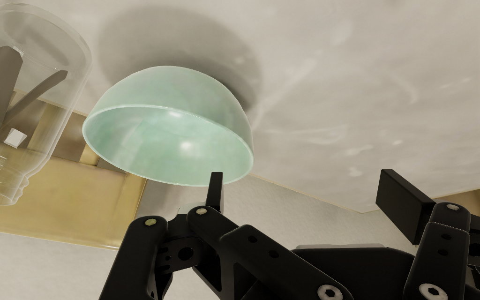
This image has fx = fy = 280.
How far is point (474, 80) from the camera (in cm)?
23.4
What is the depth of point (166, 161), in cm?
31.8
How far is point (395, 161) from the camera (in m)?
0.37
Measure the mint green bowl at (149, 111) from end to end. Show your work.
Actual size ≈ 12.0 cm
Opposite edges: (92, 108), (253, 140)
Apparent size = √((253 - 92)² + (140 - 108)²) = 164 px
